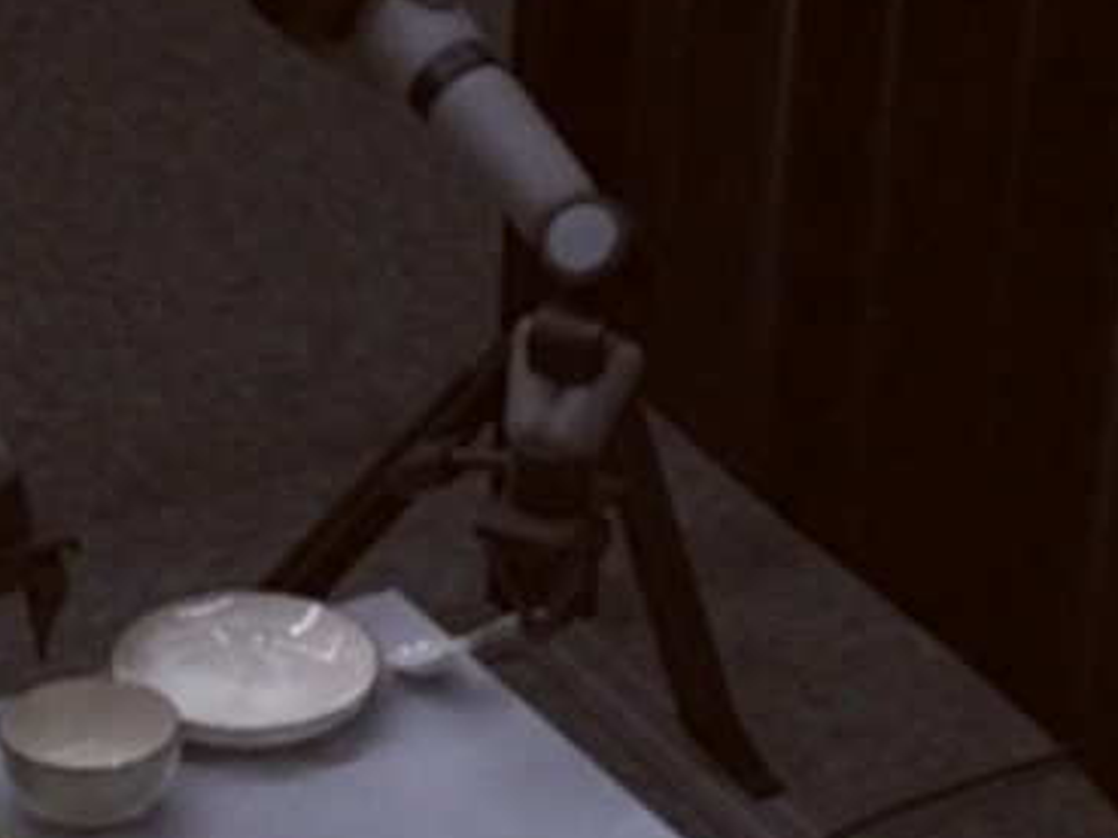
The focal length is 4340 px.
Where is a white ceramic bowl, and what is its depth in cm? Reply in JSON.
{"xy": [92, 724], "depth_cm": 278.6}
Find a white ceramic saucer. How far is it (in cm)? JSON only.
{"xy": [253, 663], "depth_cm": 289.4}
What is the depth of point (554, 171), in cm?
276.1
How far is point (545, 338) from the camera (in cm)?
274.9
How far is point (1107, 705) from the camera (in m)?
3.890
